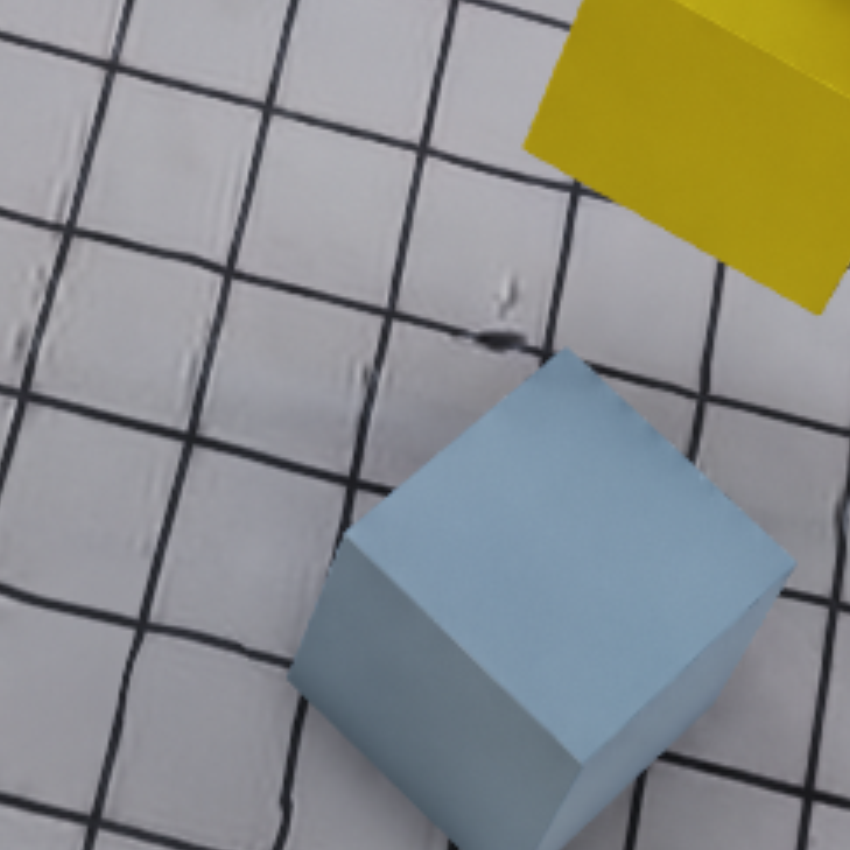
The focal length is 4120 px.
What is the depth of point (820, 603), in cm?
95.5
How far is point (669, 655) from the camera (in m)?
0.86
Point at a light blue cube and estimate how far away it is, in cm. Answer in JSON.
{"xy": [473, 641], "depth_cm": 84.8}
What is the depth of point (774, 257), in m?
0.83
